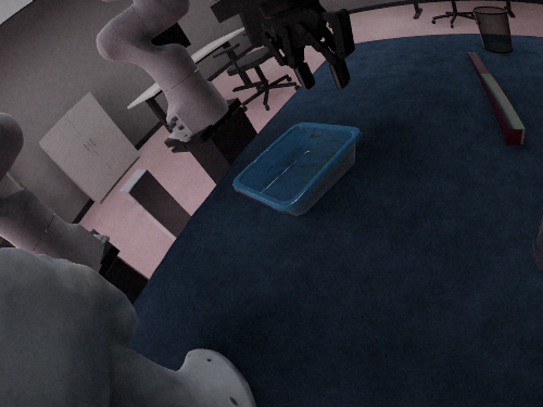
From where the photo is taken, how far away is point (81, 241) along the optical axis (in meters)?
0.48

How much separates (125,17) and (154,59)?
13.3 cm

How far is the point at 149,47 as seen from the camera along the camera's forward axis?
1.758ft

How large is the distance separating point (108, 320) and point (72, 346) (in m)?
0.06

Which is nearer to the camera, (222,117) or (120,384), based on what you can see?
(120,384)

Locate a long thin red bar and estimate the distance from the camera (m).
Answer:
(494, 94), 0.292 m

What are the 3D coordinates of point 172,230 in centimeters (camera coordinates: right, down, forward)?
(-28.4, 7.5, 74.7)

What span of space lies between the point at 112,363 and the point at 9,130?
1.526ft

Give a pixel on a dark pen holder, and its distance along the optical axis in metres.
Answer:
(490,27), 0.355 metres

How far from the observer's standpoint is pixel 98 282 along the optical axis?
7.23 inches

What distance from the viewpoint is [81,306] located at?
0.482ft

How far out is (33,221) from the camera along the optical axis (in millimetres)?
383

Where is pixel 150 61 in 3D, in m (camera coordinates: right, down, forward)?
(-0.295, -0.339, 0.556)

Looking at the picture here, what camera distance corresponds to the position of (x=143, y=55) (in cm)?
54.1

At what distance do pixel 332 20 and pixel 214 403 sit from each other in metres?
0.40

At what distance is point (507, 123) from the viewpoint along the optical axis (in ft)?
0.80

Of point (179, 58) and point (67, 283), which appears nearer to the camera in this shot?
point (67, 283)

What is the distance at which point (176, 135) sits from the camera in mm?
757

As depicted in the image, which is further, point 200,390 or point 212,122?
point 212,122
